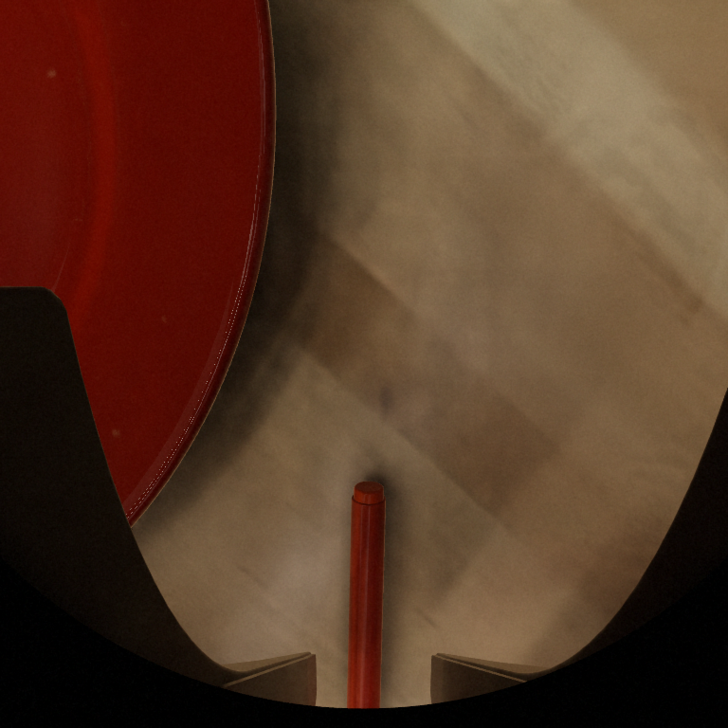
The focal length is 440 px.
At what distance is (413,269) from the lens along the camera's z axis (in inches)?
4.36

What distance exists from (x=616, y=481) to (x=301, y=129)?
12.2cm

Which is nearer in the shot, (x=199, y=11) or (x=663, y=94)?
(x=199, y=11)

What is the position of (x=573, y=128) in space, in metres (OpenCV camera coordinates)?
(0.050, -0.057, 0.106)

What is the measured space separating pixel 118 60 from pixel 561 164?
100 millimetres

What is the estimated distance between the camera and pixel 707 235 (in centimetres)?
11.0

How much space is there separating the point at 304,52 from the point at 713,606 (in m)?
0.123

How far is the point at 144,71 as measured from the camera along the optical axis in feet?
0.285

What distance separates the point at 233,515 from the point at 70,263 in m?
0.076

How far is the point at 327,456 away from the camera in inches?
4.63

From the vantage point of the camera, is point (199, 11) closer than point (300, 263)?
Yes

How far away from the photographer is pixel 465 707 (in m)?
0.014

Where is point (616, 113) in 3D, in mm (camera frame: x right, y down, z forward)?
(61, -60, 106)

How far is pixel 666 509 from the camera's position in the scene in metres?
0.120

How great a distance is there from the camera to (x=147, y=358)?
0.092m

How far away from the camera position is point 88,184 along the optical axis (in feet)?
0.337
